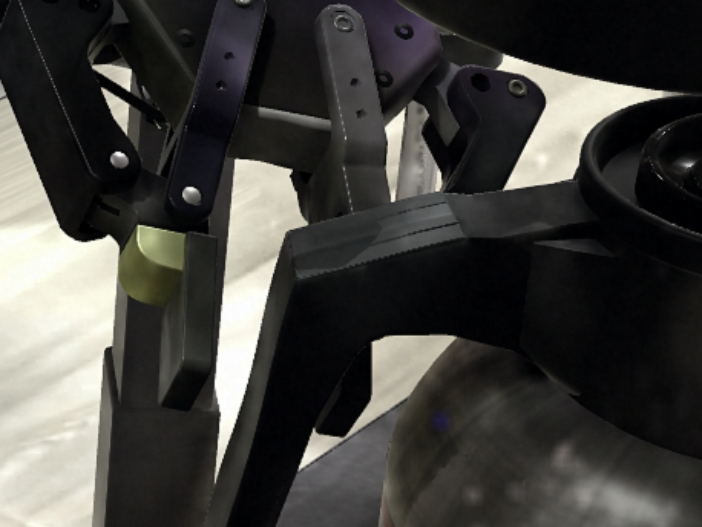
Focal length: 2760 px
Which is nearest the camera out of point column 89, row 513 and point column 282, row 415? Point column 282, row 415.
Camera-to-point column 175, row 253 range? About 63.8 centimetres.
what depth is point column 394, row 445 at About 65.9 centimetres.
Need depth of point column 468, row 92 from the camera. About 68.3 centimetres.
